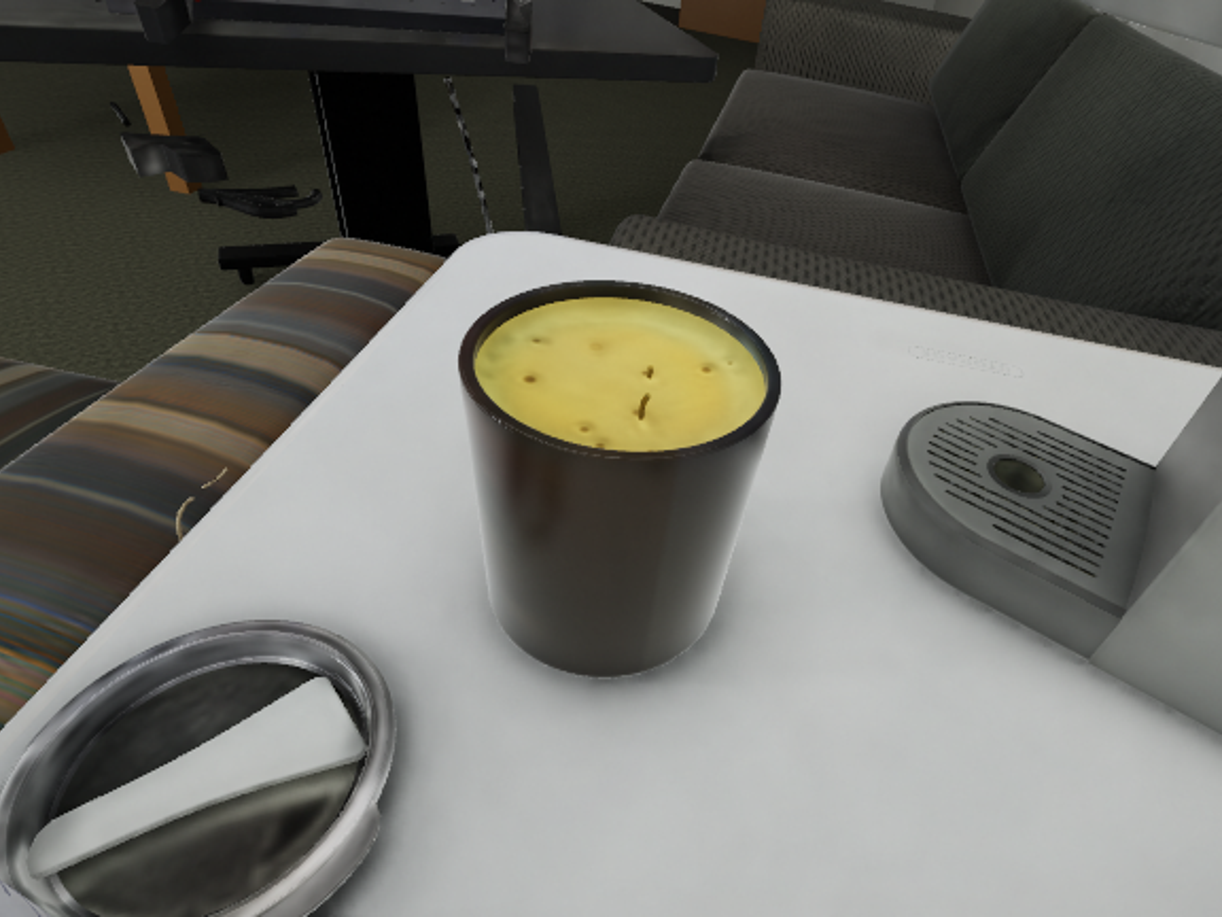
The estimated length of the dark cylindrical container at (580,572) is 12.9 cm.
The dark cylindrical container at (580,572) has a depth from the camera of 20.0 cm.
Edge to edge, the dark cylindrical container at (580,572) spans 7.8 cm.
